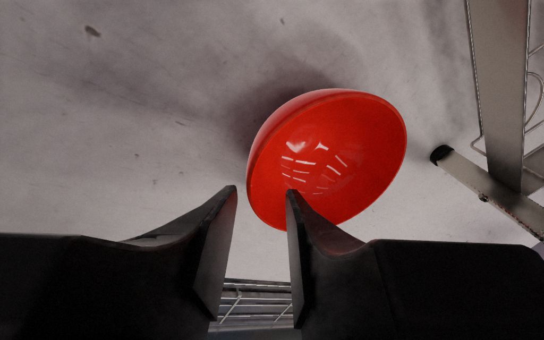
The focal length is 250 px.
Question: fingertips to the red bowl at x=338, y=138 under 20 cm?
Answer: yes

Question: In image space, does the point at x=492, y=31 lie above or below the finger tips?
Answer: above

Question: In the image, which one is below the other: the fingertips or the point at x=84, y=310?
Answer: the point at x=84, y=310

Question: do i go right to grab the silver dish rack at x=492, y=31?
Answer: yes

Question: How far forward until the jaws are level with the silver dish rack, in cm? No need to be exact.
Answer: 6

